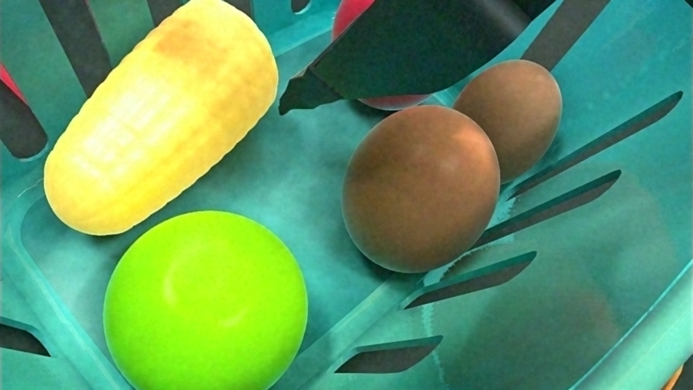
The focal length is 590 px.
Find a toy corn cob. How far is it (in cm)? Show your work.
Position in the image: (105, 191)
Edges: (61, 220), (256, 25)
Apparent size = sqrt((256 - 61)**2 + (220 - 25)**2) = 276 px
Physical size ~ 8.3 cm
Depth = focal length * physical size / apparent size = 590 * 8.3 / 276 = 17.7 cm
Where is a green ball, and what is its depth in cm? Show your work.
Position in the image: (203, 335)
Edges: (104, 300), (307, 300)
Apparent size = 307 - 104 = 203 px
Physical size ~ 5.3 cm
Depth = focal length * physical size / apparent size = 590 * 5.3 / 203 = 15.4 cm
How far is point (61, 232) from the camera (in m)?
0.194
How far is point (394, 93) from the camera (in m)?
0.117
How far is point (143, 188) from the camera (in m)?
0.170
